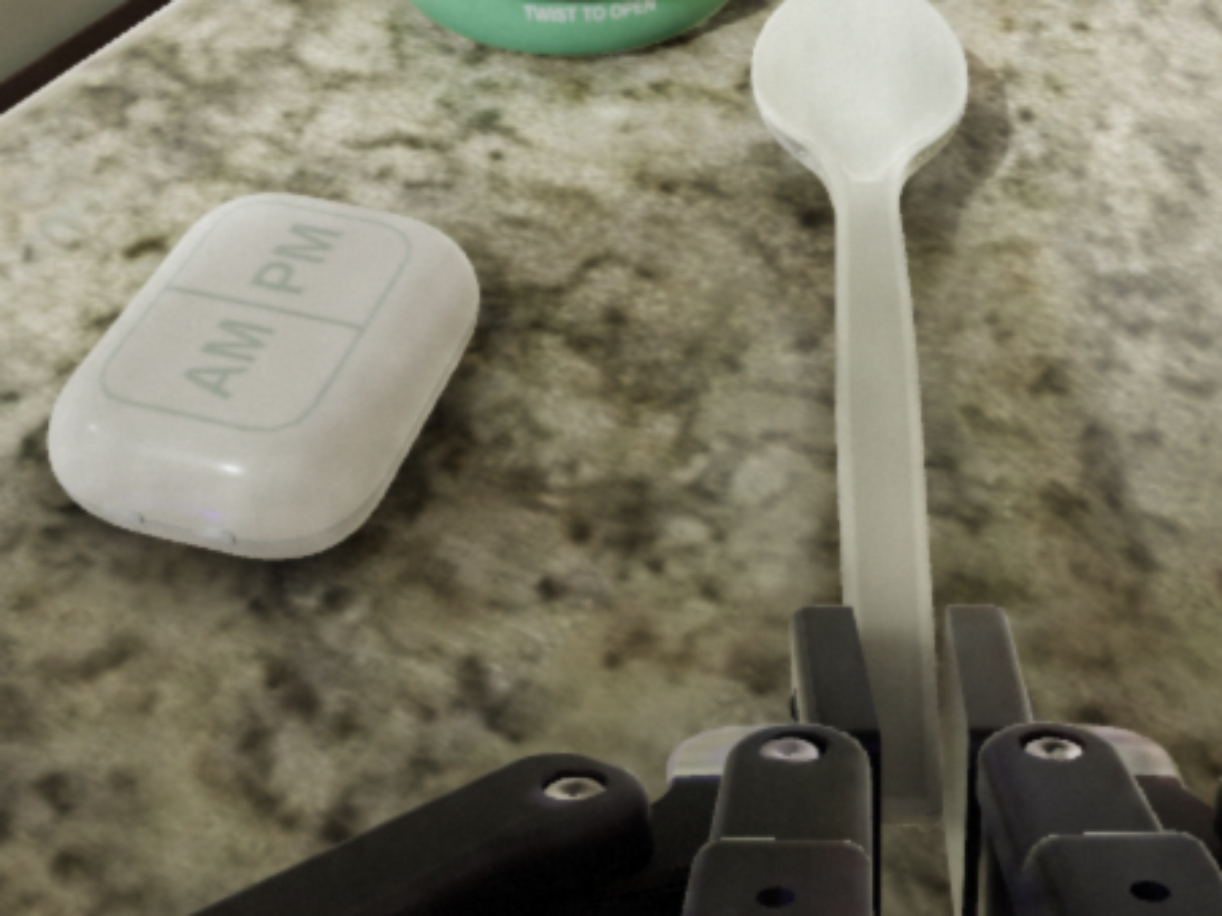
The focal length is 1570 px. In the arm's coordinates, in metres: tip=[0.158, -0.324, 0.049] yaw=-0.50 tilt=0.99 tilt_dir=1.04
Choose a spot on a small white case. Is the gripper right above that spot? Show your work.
Small white case: pixel (348, 340)
Where the gripper would land: (870, 788)
Offset right in the picture ≈ -0.069 m
Offset up in the picture ≈ 0.051 m
Picture right, in the arm's axes = (cos(yaw), sin(yaw)) = (cos(-0.50), sin(-0.50)) = (0.878, -0.479)
Picture up, in the arm's axes = (-sin(yaw), cos(yaw)) = (0.479, 0.878)
Move = offset right × picture right + offset up × picture up = -0.069 × (0.878, -0.479) + 0.051 × (0.479, 0.878) = (-0.036, 0.078) m
Goal = tip + move = (0.158, -0.324) + (-0.036, 0.078) = (0.122, -0.246) m
Length of the move = √((-0.036)² + 0.078²) = 0.086 m
Lined up (within 0.02 m)? 0.086 ≥ 0.02, so no
